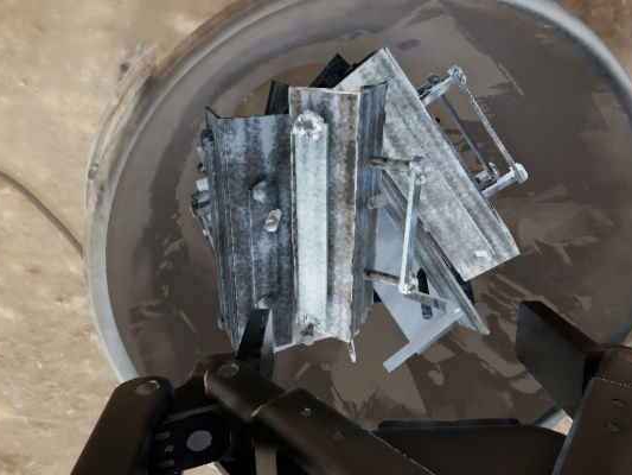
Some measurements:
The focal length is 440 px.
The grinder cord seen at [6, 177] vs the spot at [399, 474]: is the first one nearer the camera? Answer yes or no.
no

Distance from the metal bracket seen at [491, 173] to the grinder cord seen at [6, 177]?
roughly 0.475 m

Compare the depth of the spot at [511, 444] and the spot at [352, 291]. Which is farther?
The farther one is the spot at [352, 291].

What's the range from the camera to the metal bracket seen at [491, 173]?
Depth: 0.346 m.

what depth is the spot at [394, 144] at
It's about 0.295 m away.

